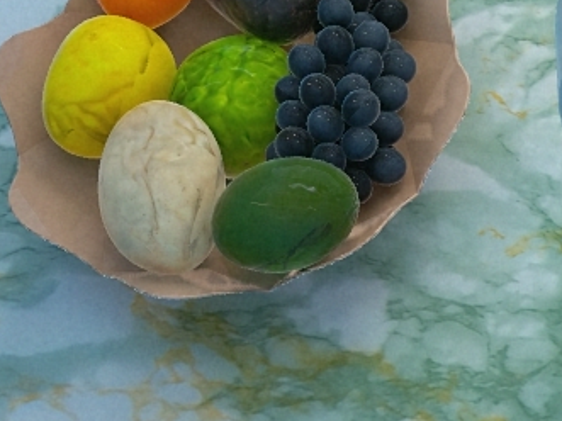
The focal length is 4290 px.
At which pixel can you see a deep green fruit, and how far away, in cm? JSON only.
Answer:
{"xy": [275, 194], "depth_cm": 208.4}

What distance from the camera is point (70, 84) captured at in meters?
2.16

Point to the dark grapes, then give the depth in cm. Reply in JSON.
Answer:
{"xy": [335, 97], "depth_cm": 213.7}

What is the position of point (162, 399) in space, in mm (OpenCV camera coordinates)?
(-60, 95, 2155)

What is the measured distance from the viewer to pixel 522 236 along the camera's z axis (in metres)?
2.16

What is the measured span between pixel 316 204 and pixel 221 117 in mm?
96

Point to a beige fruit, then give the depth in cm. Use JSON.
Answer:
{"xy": [146, 182], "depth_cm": 211.6}

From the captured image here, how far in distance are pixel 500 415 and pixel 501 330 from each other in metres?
0.05

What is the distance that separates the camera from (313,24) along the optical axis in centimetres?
218.2

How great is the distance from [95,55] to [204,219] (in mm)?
107

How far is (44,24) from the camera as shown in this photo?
7.279 ft

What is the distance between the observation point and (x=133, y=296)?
2.19 metres

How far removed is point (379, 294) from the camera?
2.16 metres

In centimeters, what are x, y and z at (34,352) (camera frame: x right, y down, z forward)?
(-12.5, 7.2, 218.6)

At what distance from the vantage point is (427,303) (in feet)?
7.05

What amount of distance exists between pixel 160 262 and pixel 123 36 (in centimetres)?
12.2

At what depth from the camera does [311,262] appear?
209.7cm
